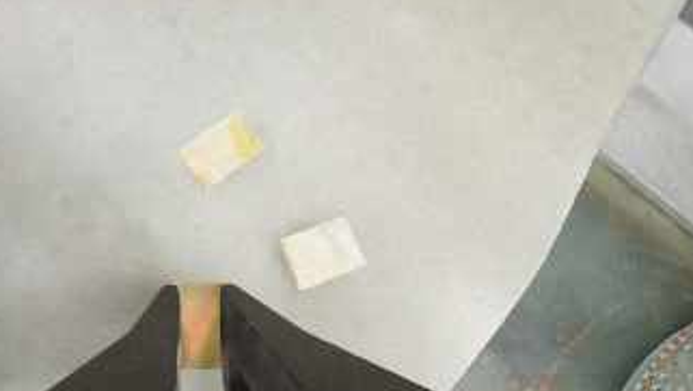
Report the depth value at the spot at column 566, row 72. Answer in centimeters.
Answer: 16 centimeters
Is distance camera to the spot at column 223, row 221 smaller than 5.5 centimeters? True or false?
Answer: False
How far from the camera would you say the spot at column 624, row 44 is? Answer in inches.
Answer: 7 inches
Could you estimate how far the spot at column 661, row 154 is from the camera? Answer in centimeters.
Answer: 33 centimeters
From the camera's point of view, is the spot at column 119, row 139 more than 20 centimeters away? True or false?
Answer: False
